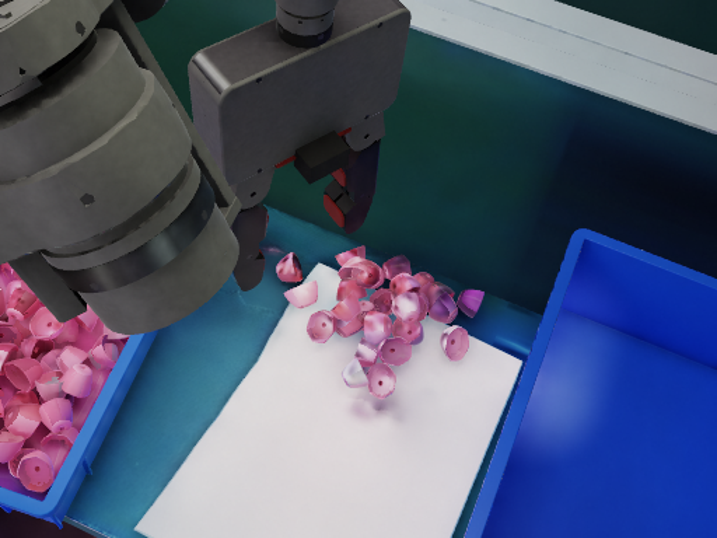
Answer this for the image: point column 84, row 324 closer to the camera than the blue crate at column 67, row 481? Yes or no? no
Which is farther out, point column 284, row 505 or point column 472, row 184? point column 472, row 184
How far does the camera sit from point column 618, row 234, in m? about 1.081 m
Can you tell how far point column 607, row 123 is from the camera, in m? about 1.176 m
